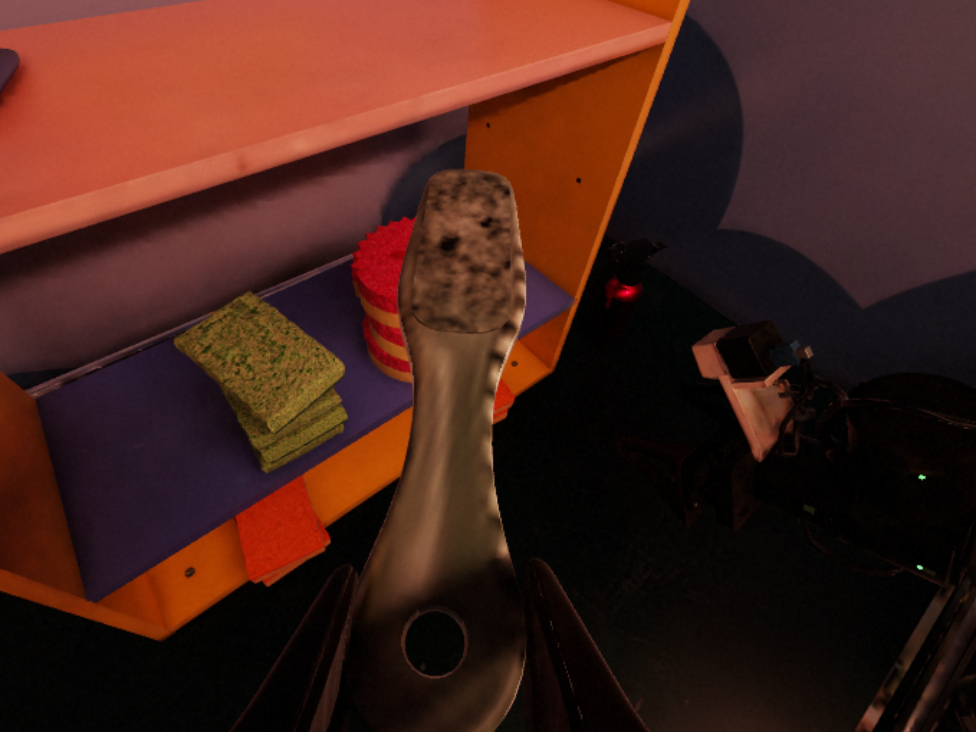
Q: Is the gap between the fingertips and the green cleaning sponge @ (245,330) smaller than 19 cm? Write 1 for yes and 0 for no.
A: 0
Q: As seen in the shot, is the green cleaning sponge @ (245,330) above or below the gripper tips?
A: above
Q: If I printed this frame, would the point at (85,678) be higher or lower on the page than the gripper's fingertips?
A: lower
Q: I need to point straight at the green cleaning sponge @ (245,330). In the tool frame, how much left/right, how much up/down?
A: 15.2 cm to the left and 6.6 cm down
